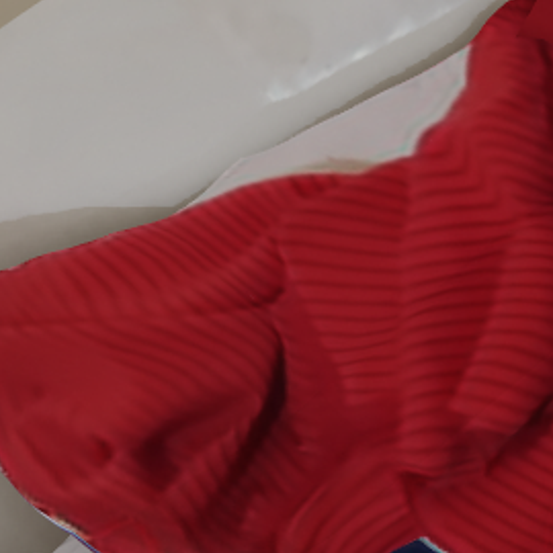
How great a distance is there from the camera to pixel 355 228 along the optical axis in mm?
341

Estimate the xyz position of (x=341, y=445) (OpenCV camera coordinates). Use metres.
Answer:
(0.018, 0.047, 0.321)

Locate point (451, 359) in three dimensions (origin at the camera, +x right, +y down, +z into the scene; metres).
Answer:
(0.047, 0.022, 0.312)

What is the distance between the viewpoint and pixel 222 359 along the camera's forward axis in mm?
321

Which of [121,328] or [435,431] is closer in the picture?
[435,431]

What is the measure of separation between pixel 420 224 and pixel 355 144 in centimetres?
3.9

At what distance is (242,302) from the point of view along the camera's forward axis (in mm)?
332

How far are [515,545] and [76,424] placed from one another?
123 mm

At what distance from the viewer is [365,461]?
31.3 centimetres

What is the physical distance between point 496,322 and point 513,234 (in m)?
0.031

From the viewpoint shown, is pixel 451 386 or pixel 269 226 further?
pixel 269 226

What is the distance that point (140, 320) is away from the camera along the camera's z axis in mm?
328

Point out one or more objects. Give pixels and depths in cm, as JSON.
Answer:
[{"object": "red ribbed garment", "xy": [521, 234], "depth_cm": 32.5}]

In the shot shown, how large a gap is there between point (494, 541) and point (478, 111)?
5.03 inches

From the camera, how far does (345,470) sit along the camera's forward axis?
1.036 ft

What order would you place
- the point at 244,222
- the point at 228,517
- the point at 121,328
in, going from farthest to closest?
1. the point at 244,222
2. the point at 121,328
3. the point at 228,517

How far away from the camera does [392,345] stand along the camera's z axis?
0.322m

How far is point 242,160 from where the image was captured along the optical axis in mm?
366
